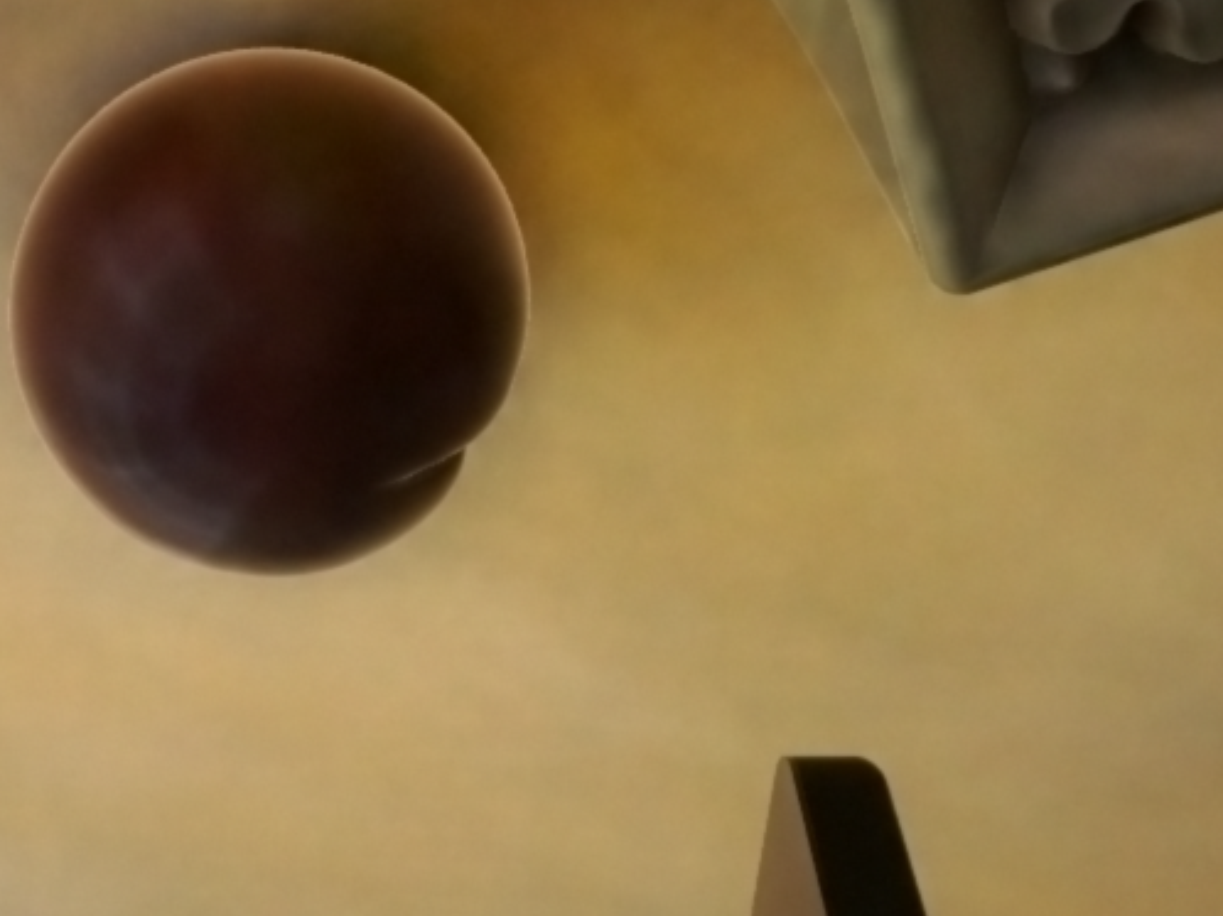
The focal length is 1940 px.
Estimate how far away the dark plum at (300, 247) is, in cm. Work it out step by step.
Actual span ≈ 5.1 cm
Opposite edges: (125, 534), (402, 82)
Span in pixels = √((402 - 125)² + (534 - 82)²) = 530 px
Distance = focal length × actual span / span in pixels = 1940 × 5.1 / 530 = 18.7 cm
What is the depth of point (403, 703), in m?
0.267
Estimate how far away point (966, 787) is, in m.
0.277
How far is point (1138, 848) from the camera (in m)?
0.284
